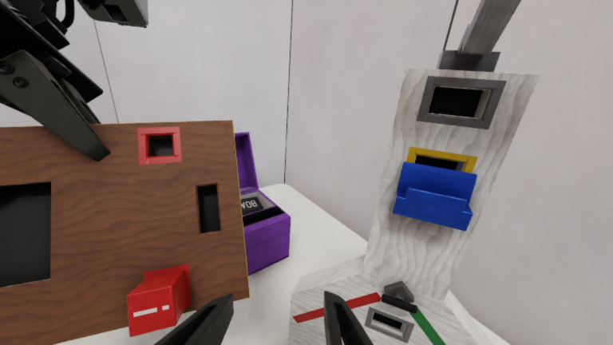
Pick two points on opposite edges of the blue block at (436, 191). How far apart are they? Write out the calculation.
Real span: about 3.3 cm
Opposite edges: (429, 222), (442, 168)
Span in pixels = sqrt((442 - 429)^2 + (222 - 168)^2) = 56 px
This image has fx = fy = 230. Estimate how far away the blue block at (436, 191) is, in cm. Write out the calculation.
Distance from the camera = focal length * real span / span in pixels = 230 * 3.3 / 56 = 13.6 cm
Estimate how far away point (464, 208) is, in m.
0.13
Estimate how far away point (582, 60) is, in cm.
23.2
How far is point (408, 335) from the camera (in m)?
0.19
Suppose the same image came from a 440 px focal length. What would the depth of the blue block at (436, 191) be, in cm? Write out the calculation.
Distance from the camera = focal length * real span / span in pixels = 440 * 3.3 / 56 = 25.9 cm
